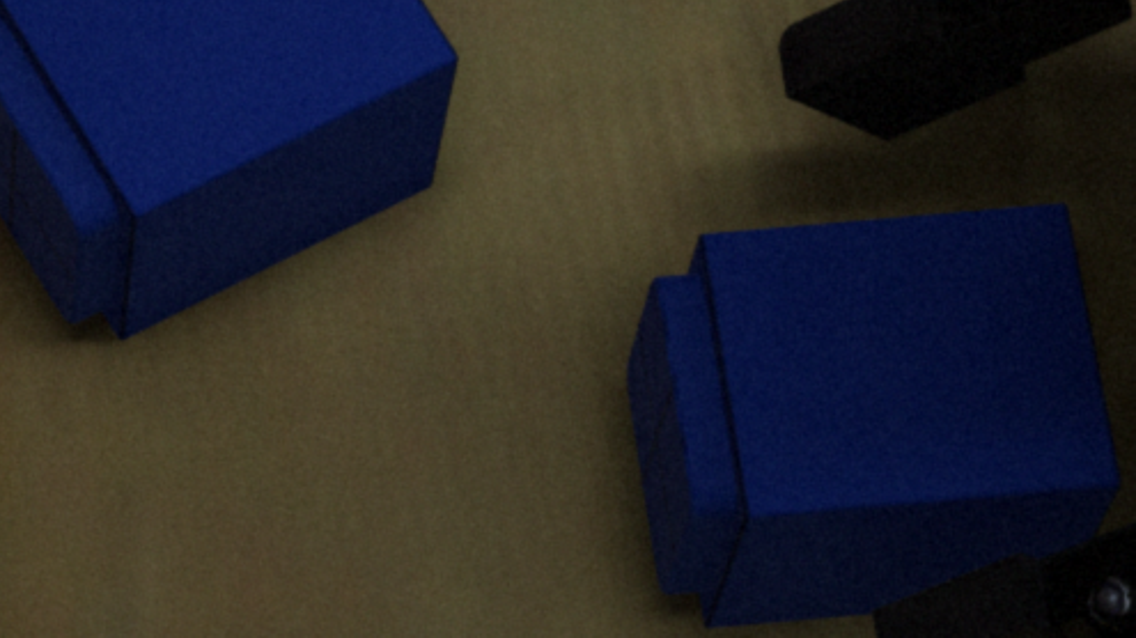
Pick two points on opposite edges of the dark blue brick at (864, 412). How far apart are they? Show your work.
Actual span ≈ 4.9 cm
Edge pixels: (636, 445), (1101, 379)
Apparent span = √((1101 − 636)² + (445 − 379)²) = 470 px
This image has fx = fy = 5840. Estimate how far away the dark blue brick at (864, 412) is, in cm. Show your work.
Depth = focal length × actual span ÷ apparent span = 5840 × 4.9 ÷ 470 = 60.9 cm
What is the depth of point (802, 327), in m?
0.589
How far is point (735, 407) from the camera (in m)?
0.585
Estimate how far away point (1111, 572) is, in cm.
56.1
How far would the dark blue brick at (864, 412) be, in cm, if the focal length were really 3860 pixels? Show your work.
Depth = focal length × actual span ÷ apparent span = 3860 × 4.9 ÷ 470 = 40.2 cm
